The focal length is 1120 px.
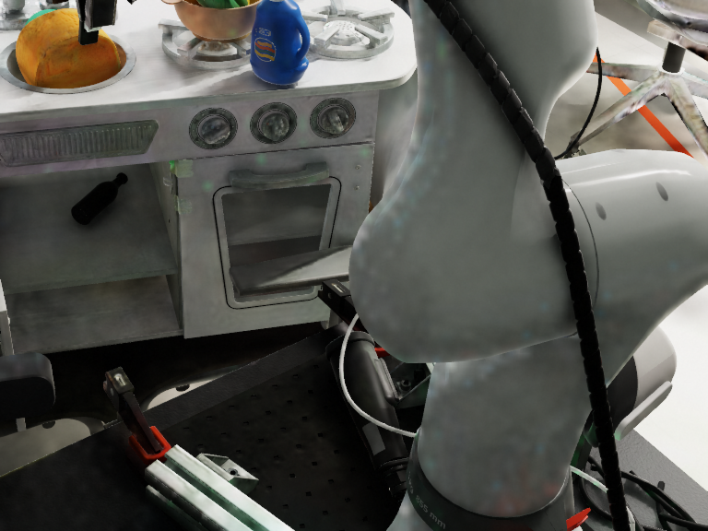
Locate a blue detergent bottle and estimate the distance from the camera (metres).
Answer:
(277, 63), 1.323 metres

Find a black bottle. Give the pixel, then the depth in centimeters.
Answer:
(87, 207), 152.8 centimeters

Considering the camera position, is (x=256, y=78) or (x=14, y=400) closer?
(x=14, y=400)

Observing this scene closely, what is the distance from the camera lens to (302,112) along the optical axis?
1.38 metres

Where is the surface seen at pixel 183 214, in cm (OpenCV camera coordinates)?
(-21.6, -6.5, 142.2)

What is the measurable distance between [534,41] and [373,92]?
29.85 inches

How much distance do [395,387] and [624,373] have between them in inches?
10.00

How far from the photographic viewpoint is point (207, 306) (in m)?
1.53

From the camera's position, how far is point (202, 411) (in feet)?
3.54

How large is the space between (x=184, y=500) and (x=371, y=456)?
0.579 ft

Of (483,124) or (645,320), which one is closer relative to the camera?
(483,124)

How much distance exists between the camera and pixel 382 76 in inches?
54.43

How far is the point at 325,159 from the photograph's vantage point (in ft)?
4.69

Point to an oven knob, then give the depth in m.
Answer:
(217, 126), 1.345 m

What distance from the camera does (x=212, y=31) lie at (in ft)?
4.41

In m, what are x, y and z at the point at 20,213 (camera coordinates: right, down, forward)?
(-0.464, -0.072, 1.559)

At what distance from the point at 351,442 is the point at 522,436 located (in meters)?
0.36

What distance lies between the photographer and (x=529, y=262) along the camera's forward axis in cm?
63.5

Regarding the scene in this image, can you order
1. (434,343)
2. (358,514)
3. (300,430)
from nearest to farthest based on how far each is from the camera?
(434,343)
(358,514)
(300,430)

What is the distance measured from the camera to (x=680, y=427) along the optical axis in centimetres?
220.0
